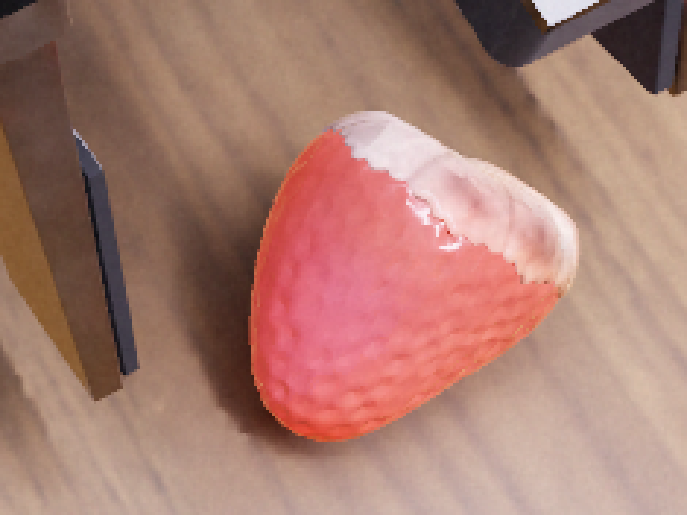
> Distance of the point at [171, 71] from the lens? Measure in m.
Somewhere near 0.330 meters.
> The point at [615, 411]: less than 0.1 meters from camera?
no
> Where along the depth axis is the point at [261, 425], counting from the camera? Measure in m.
Somewhere near 0.307 meters.
